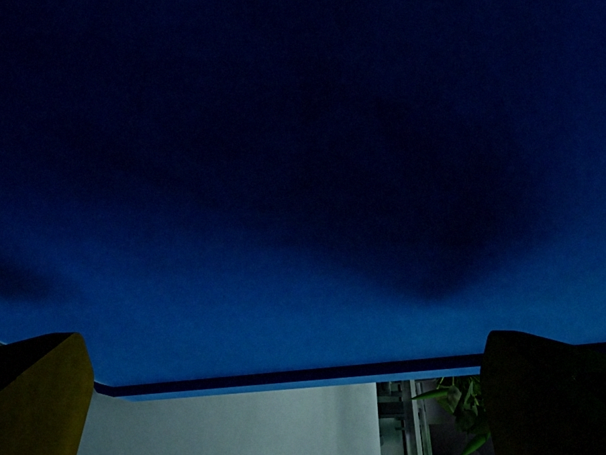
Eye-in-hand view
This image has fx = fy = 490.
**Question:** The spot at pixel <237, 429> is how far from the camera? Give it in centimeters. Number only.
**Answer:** 29.3

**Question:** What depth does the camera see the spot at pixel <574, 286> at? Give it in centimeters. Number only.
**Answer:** 9.4

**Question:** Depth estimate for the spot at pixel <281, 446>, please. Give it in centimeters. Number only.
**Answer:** 37.2

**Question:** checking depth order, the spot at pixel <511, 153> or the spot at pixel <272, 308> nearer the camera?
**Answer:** spot at pixel <511, 153>

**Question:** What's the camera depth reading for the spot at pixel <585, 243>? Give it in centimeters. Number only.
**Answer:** 8.1

